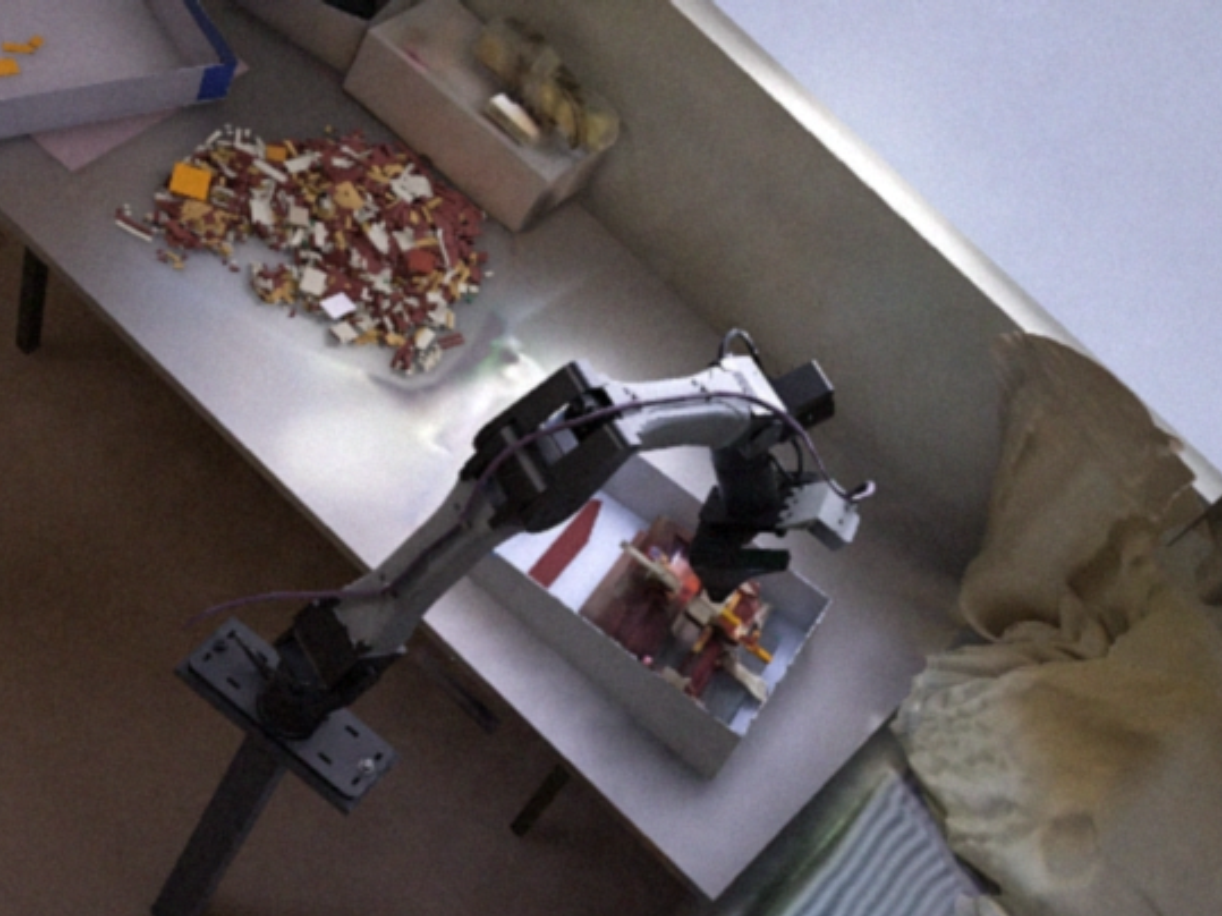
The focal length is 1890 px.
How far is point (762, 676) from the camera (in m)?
2.069
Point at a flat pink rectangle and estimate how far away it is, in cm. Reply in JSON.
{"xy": [69, 143], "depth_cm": 204.0}
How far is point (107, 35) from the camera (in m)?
2.148
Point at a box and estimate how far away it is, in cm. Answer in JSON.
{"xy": [425, 53], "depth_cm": 225.6}
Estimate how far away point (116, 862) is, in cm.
212.5
